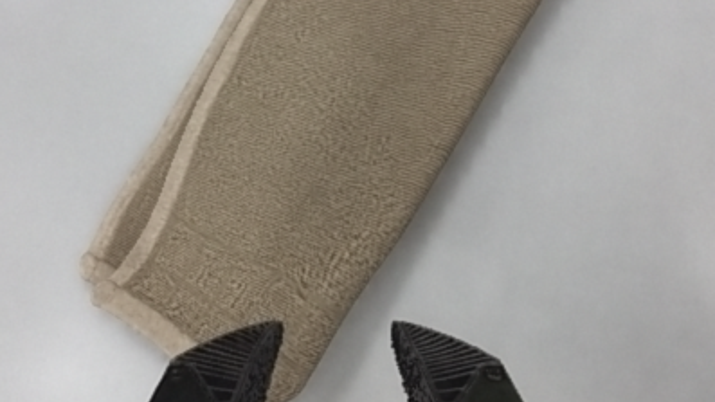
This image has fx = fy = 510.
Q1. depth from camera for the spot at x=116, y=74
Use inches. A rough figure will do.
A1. Its depth is about 14 inches.

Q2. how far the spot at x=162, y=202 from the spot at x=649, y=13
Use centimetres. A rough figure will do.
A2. Best guess: 28 centimetres.

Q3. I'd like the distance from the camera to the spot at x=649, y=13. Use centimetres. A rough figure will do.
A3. About 27 centimetres.

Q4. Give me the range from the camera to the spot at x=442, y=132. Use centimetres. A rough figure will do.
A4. Close to 27 centimetres.

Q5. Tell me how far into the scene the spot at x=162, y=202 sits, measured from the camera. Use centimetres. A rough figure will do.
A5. I'd say 31 centimetres.

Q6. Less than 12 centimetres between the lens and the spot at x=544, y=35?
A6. Nope.

